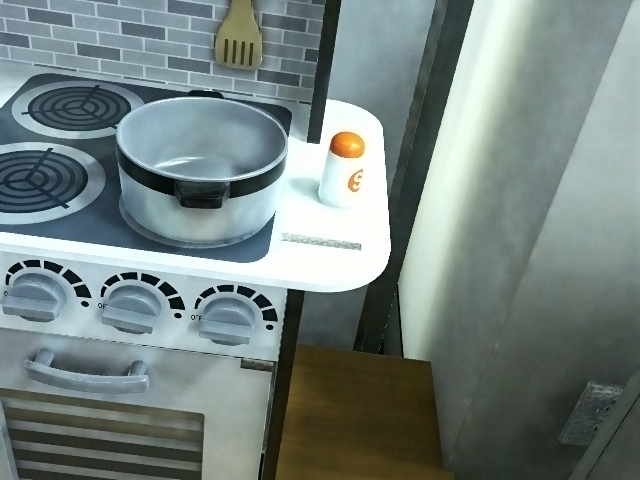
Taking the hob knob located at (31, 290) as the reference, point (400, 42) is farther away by 410 mm.
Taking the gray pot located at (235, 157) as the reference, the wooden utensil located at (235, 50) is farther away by 90 mm.
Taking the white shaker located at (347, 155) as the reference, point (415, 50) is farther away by 383 mm.
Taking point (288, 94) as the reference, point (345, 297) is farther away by 477 mm.
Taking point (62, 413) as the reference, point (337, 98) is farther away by 339 mm.
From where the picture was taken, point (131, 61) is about 678 mm away.
